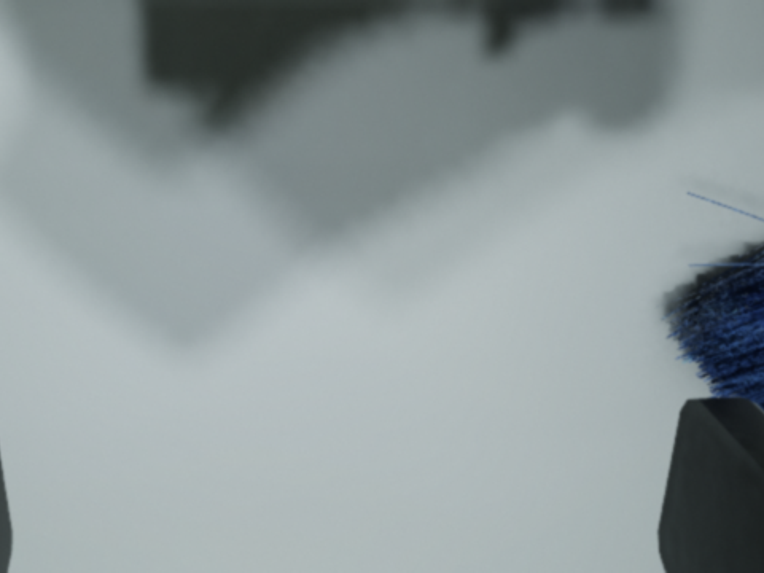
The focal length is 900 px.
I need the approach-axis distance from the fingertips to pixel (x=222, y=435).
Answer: approx. 14.9 cm
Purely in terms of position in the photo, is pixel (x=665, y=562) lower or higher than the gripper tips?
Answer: lower
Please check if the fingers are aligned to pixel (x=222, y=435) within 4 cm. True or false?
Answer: false
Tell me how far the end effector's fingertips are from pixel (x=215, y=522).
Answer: approx. 19.5 cm
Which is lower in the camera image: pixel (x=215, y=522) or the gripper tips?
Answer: pixel (x=215, y=522)
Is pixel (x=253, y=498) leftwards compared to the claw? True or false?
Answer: true
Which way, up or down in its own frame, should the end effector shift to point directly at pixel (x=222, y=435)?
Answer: down
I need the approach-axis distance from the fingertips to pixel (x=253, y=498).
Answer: approx. 14.9 cm
